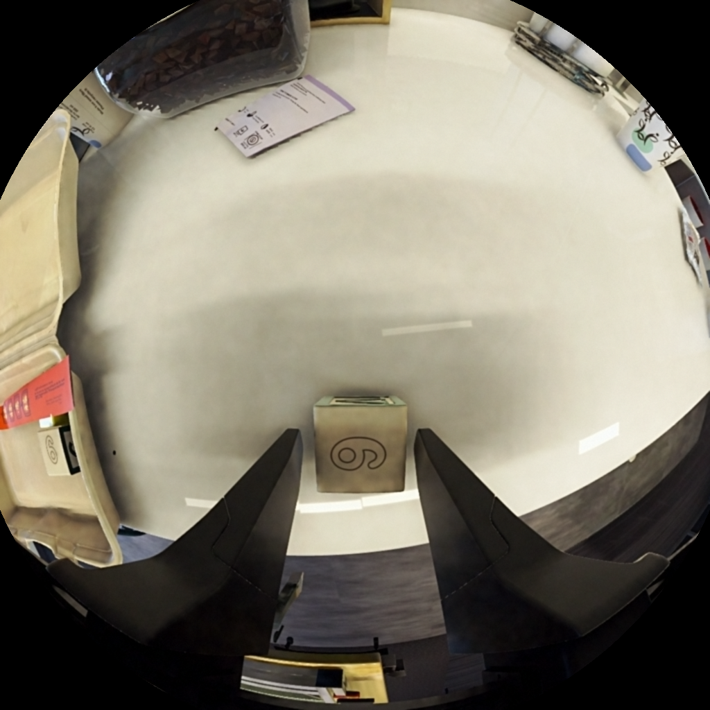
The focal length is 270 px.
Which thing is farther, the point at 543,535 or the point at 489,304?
the point at 543,535

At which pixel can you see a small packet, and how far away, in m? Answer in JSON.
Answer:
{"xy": [264, 127], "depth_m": 0.115}

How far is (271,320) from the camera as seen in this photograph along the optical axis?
0.374 ft

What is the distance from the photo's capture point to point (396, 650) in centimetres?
89.8

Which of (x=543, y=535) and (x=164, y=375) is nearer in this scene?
(x=164, y=375)

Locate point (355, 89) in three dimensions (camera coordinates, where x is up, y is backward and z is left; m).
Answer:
(0.187, -0.122, 0.000)

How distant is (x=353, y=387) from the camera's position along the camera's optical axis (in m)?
0.112

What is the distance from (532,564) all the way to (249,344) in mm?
123

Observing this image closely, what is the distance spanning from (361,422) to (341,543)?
7.7 centimetres

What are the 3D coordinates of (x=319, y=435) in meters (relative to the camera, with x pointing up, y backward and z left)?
(-0.025, -0.081, 0.011)

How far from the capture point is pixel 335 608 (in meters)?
0.921

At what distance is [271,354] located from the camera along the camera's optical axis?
113mm

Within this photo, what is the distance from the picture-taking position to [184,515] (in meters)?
0.110

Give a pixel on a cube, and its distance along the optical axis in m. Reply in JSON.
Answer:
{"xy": [356, 426], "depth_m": 0.081}

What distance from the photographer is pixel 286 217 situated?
117 millimetres

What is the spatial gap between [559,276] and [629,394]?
0.100 meters

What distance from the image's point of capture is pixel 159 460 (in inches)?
4.38

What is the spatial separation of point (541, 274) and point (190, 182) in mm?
212
